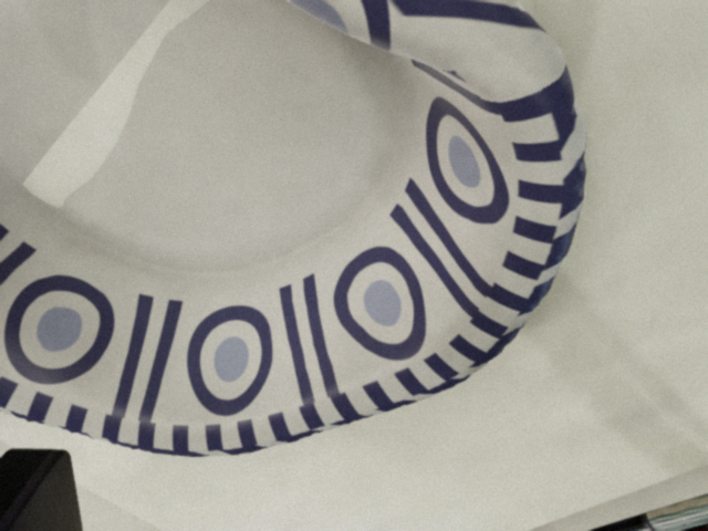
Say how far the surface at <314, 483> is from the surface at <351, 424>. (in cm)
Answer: Around 3.4cm.
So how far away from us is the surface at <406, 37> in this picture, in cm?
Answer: 7.6cm from the camera.
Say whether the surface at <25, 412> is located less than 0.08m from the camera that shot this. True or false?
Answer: false
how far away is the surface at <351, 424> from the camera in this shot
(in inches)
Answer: 7.2in, roughly.
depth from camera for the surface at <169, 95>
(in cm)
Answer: I'd say 12.6cm.
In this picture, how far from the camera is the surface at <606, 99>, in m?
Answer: Maybe 0.118m.
